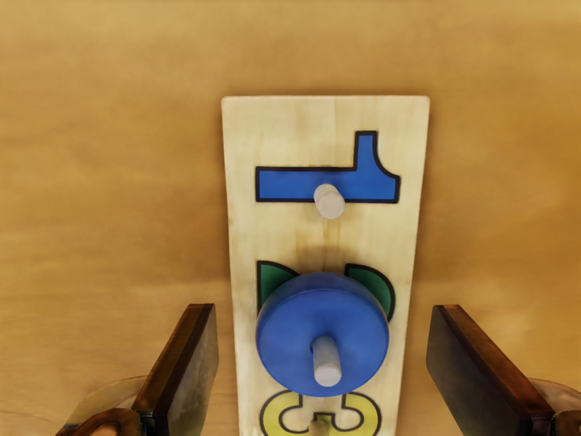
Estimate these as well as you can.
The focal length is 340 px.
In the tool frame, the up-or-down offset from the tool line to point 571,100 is 64 mm up.
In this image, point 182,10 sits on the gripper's left.
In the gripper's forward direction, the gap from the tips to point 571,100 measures 14 mm.
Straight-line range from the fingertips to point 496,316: 64 mm.
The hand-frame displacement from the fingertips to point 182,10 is 38 mm left, 87 mm up and 14 mm forward.
